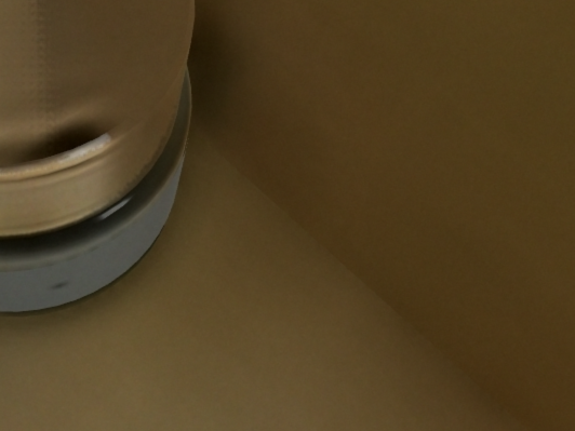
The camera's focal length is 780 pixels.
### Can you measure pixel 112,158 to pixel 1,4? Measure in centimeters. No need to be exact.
2 centimetres.

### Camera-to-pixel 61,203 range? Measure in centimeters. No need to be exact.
10 centimetres.

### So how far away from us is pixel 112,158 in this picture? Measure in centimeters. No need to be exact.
9 centimetres.

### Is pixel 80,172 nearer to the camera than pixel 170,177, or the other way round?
Pixel 80,172.

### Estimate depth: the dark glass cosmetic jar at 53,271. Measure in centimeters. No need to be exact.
11 centimetres.

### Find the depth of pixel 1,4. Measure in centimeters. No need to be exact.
9 centimetres.

